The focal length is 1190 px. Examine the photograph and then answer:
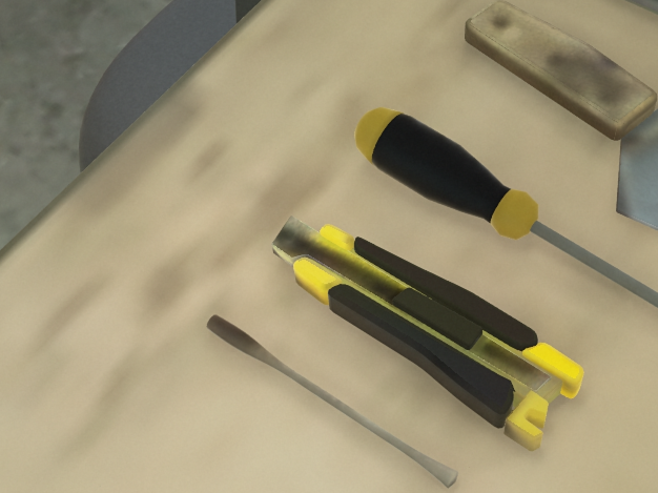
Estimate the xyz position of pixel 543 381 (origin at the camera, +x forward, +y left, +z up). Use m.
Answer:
(0.468, -0.084, -0.053)

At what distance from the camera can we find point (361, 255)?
0.506m

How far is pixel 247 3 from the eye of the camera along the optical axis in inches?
46.80

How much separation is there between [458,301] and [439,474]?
0.072m

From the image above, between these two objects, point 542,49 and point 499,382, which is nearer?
point 499,382

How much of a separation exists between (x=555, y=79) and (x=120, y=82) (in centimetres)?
96.7

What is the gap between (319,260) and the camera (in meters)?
0.505

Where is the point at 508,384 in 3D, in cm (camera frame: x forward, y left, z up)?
(46.5, -7.0, -5.4)

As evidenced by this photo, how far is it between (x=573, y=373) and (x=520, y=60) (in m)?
0.167

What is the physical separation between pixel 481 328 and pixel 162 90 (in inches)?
39.46

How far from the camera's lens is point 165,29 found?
4.861 feet

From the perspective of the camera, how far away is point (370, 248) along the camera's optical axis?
503 millimetres

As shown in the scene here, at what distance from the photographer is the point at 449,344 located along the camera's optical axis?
48.0 cm

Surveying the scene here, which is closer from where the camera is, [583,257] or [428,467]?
[428,467]

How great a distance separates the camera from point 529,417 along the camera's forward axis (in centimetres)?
46.8

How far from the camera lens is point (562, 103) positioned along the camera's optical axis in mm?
557

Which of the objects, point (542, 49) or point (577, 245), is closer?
point (577, 245)
